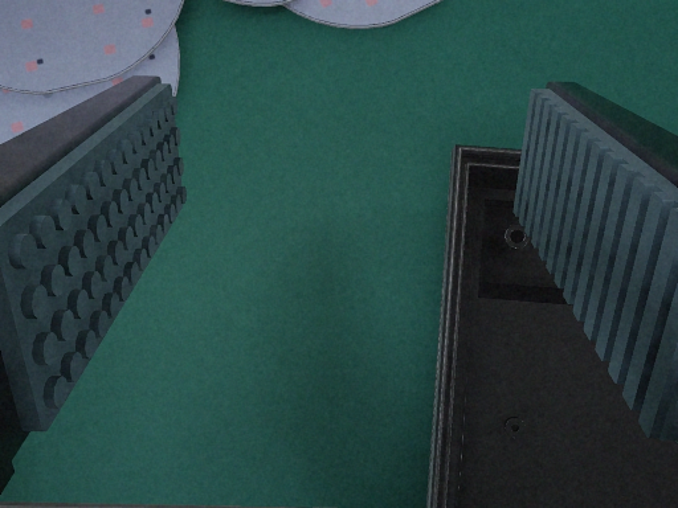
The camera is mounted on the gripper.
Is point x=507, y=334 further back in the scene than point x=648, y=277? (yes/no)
yes
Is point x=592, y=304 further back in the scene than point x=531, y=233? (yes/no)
no
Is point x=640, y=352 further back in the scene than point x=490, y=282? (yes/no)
no
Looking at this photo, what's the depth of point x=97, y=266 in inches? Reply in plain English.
About 2.9 in.
